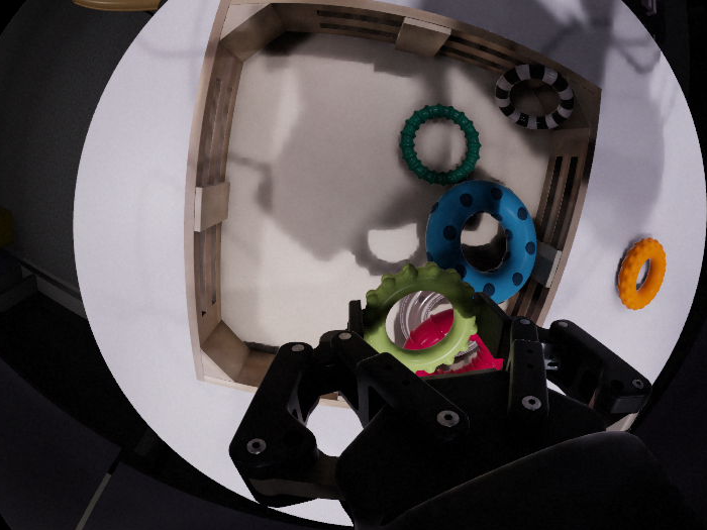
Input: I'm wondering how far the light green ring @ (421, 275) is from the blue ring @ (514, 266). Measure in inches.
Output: approximately 4 in
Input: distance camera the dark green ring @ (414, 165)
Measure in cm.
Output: approximately 20 cm
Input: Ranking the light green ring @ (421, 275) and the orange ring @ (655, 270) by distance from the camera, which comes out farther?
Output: the orange ring
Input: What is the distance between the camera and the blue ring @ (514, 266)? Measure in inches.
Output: approximately 8 in
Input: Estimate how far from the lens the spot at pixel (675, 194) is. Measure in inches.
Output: approximately 8 in
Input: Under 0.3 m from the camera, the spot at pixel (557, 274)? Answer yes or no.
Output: yes
